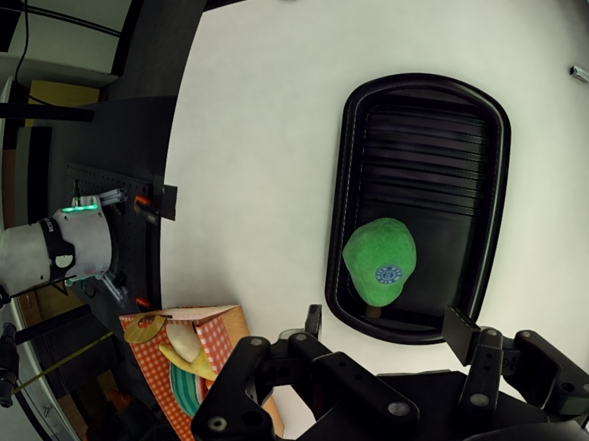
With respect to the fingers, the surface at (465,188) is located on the right.
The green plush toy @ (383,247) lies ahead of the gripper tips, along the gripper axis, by 2 inches.
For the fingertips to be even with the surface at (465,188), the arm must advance 3 inches.
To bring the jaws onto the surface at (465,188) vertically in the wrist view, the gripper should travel 3 inches up.
